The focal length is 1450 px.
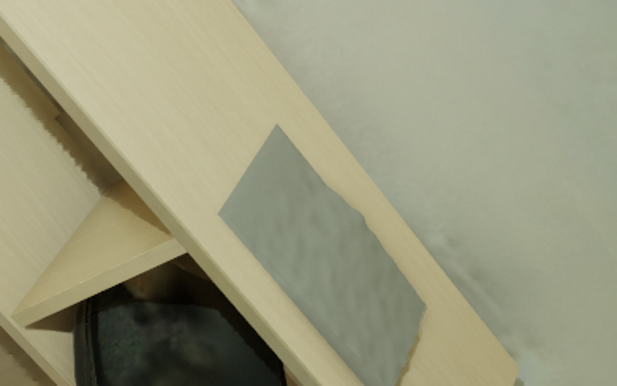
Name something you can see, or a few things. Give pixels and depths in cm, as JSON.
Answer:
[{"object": "grey flat rectangle", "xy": [312, 225], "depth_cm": 139.6}]

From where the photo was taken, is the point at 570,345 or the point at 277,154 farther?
the point at 570,345

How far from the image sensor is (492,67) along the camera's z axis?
1.42m

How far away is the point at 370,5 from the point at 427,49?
71 millimetres

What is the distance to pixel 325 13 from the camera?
1.45 m

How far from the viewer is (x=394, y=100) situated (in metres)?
1.48

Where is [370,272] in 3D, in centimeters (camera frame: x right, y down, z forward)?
(6.2, 7.9, 142.4)

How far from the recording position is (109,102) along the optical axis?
1.26m

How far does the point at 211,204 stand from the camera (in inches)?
51.51

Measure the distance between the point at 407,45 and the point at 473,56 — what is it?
0.07 meters

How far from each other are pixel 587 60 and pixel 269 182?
325 millimetres

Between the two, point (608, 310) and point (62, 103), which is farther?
point (608, 310)

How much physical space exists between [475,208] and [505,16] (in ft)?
0.79

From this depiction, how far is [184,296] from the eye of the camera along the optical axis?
1473 mm

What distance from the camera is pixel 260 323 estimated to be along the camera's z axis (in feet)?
4.31

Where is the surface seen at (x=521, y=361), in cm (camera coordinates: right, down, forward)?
(24.4, 19.3, 164.5)

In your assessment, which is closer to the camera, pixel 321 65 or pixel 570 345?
pixel 321 65

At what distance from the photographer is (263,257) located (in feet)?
4.37
